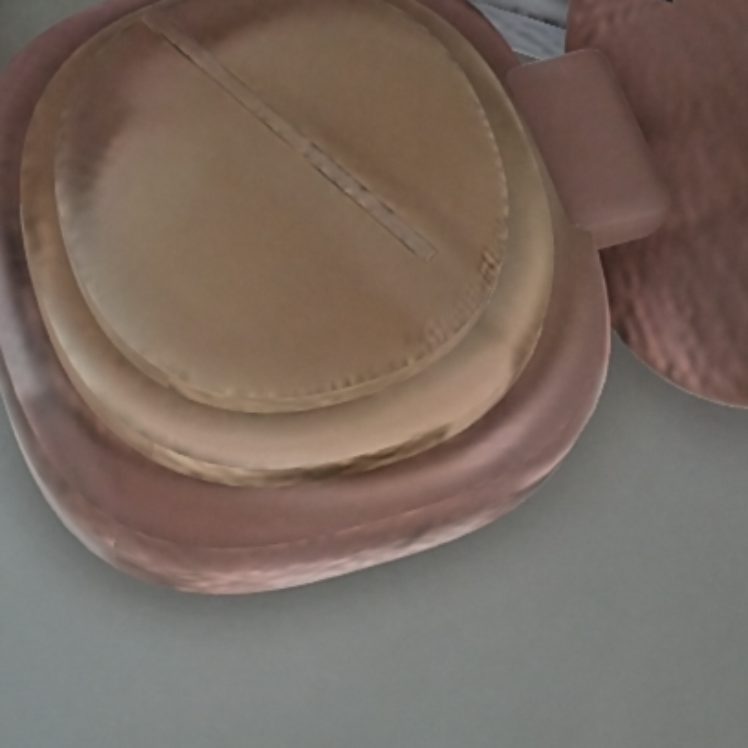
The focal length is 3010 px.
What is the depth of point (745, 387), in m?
0.33
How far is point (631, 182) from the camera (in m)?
0.34
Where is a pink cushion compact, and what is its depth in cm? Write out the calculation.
Pixel: (250, 250)
Opposite edges: (66, 249), (494, 141)
Size in pixels = sqrt((494 - 66)**2 + (249 - 141)**2) = 441 px
True size ~ 4.8 cm
Distance from the camera = focal length * true size / size in pixels = 3010 * 4.8 / 441 = 32.8 cm
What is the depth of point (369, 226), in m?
0.32
